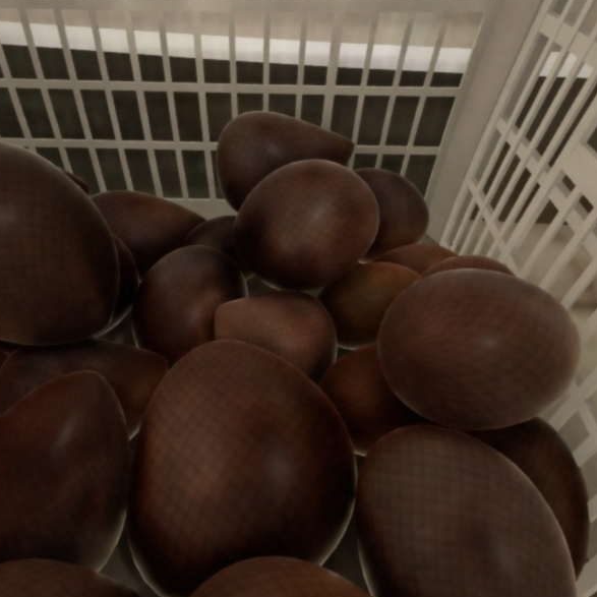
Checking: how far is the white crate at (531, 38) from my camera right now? 209 mm
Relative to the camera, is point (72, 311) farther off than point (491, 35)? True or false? false
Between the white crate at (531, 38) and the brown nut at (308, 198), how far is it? 117 mm
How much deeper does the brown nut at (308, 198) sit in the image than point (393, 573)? 76 mm
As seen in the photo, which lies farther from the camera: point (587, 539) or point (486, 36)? point (486, 36)
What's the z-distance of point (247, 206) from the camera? 198 mm
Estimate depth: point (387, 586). 108 mm
